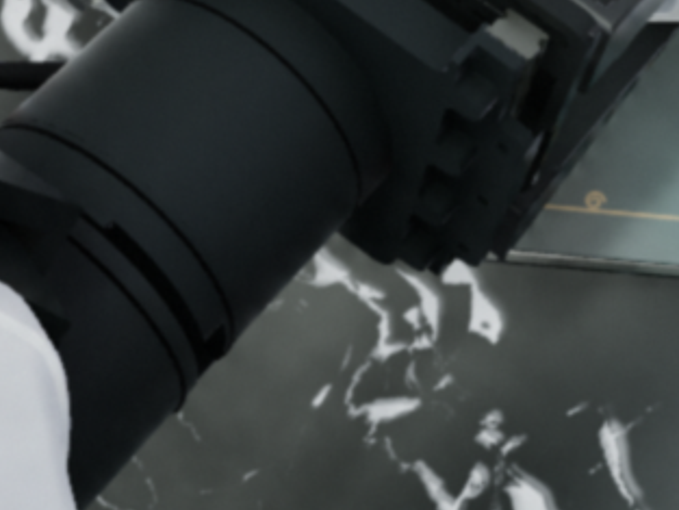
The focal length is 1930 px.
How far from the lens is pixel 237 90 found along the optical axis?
1.107 ft

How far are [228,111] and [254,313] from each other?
38 millimetres

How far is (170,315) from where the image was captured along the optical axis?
1.074ft

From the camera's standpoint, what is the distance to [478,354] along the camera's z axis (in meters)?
0.469

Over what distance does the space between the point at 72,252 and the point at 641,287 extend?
185 mm

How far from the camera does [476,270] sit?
1.542 ft

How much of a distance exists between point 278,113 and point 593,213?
0.127m

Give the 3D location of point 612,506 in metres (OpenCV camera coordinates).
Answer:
(0.065, 0.060, 0.462)

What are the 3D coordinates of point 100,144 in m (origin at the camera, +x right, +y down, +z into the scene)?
(-0.040, -0.019, 0.329)

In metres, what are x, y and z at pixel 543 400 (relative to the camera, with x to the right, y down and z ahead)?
(0.049, 0.035, 0.466)

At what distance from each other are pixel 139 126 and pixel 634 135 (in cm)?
15.3

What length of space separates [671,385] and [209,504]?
0.116 metres

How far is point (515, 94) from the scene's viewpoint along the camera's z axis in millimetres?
340

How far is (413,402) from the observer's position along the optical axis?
471mm

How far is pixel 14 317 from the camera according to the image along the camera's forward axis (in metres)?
0.226

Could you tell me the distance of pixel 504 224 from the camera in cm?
40.1

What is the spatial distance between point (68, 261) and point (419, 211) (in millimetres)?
80

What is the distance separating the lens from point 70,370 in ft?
1.037
